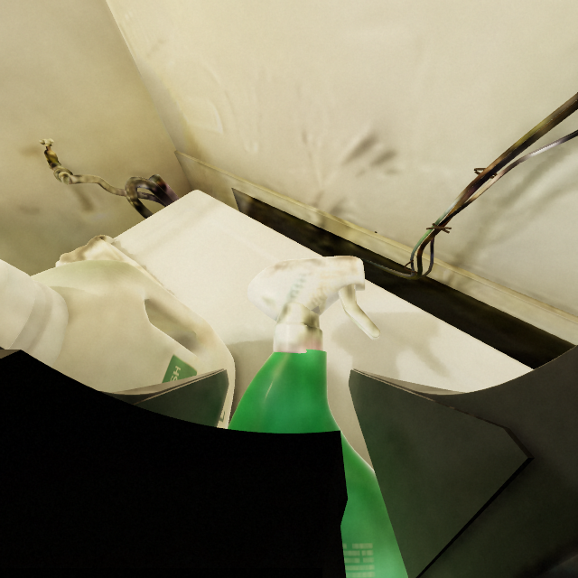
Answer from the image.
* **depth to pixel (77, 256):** 0.351 metres.
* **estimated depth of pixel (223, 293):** 0.306 metres.
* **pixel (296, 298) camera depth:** 0.157 metres.
